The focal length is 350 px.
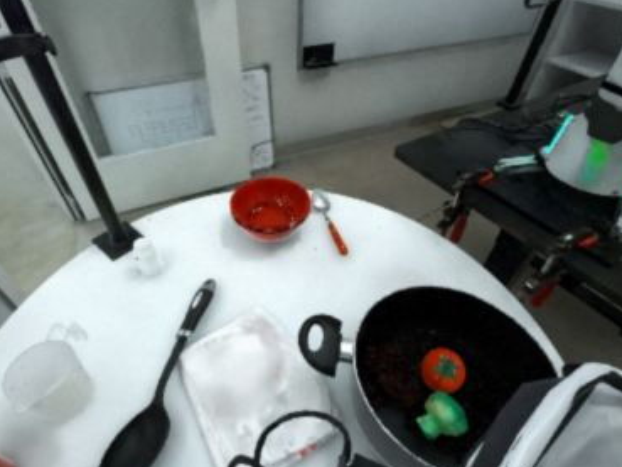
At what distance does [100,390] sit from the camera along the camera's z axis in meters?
0.493

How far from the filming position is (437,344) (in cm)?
56.7

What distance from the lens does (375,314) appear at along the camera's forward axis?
52.1 centimetres

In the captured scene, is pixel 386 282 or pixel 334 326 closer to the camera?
pixel 334 326

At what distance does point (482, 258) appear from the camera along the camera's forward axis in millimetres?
1738

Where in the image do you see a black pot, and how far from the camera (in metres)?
[388,424], 0.484 metres

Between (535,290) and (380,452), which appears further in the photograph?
(535,290)

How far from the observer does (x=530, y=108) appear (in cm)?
103.1

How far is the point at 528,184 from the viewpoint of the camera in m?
0.737

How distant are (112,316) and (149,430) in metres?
0.213

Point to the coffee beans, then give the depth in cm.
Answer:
(422, 346), 56.3 cm

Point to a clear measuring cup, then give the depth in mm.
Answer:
[66,385], 423 mm

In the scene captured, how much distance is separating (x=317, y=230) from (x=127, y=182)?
140.5 cm

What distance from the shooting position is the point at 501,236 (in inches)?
30.03

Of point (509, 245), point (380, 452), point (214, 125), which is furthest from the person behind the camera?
point (214, 125)

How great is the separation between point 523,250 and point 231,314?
0.584 metres

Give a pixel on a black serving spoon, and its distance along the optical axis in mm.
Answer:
(127, 449), 436 mm

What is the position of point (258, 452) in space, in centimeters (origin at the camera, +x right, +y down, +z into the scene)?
(-4.1, 16.8, 26.9)

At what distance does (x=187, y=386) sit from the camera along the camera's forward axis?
1.632 ft

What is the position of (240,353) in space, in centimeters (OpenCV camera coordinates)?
(-11.1, 18.6, 54.1)

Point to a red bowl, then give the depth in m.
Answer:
(267,194), 0.778 m

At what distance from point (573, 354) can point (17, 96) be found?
7.864 ft
